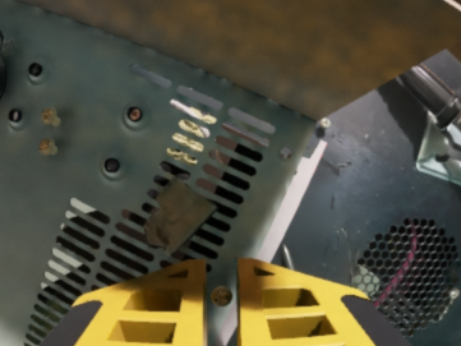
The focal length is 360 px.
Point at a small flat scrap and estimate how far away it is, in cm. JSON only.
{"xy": [176, 224], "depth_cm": 11.2}
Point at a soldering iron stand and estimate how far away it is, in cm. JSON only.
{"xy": [427, 161], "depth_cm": 19.7}
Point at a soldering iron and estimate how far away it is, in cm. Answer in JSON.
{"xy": [422, 83], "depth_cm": 17.5}
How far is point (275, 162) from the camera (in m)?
0.12
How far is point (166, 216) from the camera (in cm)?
11.2
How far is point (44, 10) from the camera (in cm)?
11.7
